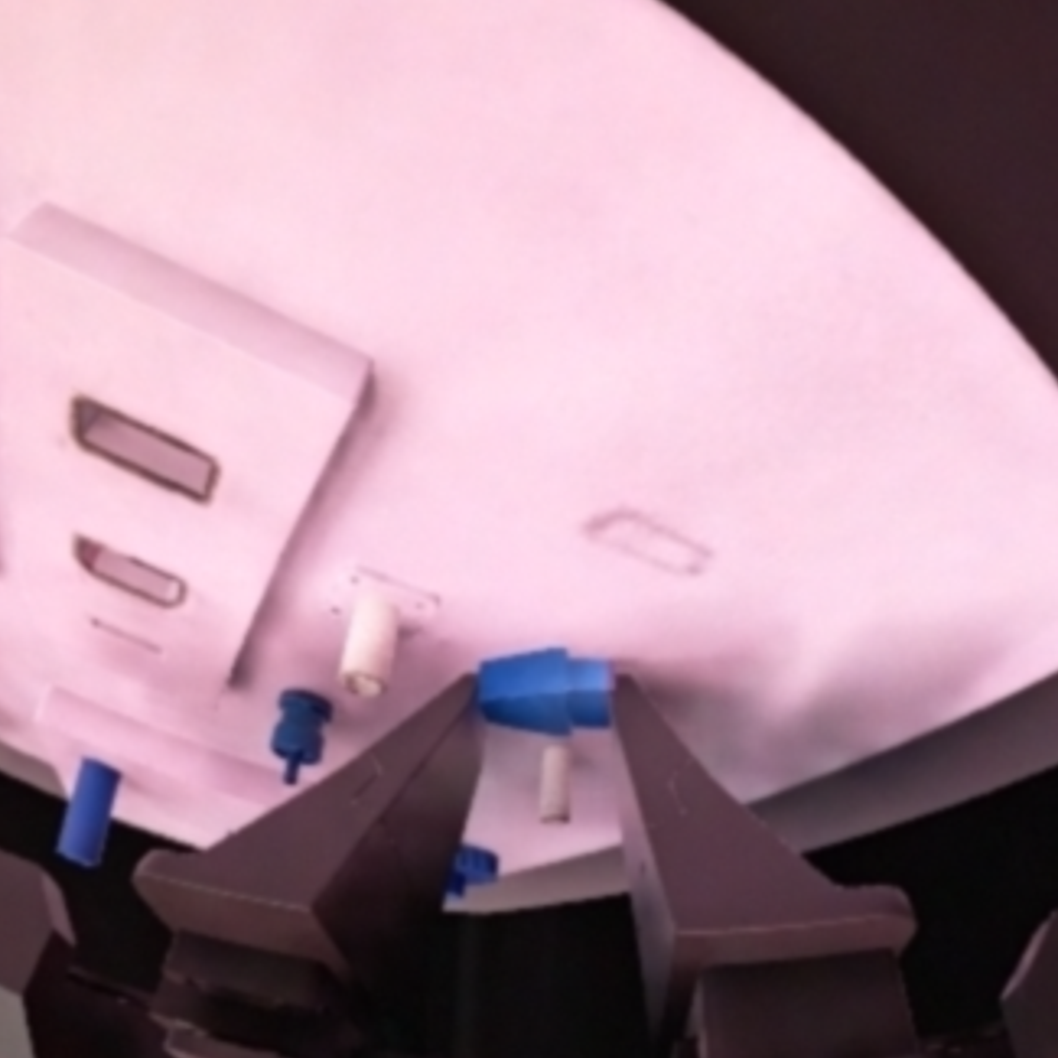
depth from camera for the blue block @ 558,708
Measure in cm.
The blue block @ 558,708 appears at a camera distance of 12.8 cm.
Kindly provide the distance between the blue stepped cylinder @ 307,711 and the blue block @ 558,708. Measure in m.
The actual distance between the blue stepped cylinder @ 307,711 and the blue block @ 558,708 is close to 0.066 m.
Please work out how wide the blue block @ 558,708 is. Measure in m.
To grasp the blue block @ 558,708, the gripper must open about 0.026 m.
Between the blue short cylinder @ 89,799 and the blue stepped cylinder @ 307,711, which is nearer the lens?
Checking the blue stepped cylinder @ 307,711 against the blue short cylinder @ 89,799, the one with less depth is the blue stepped cylinder.
